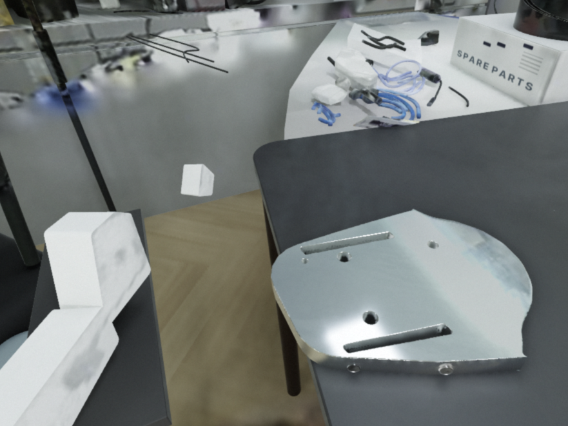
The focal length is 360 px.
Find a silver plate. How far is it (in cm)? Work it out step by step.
Location: (385, 276)
Edge pixels: (273, 291), (531, 291)
Size in the image = 531 − 273 = 258 px
Physical size ≈ 22.4 cm
Distance = focal length × physical size / size in the image = 360 × 22.4 / 258 = 31.3 cm
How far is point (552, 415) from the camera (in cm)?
25.5
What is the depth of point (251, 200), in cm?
171.6
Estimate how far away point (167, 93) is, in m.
1.368
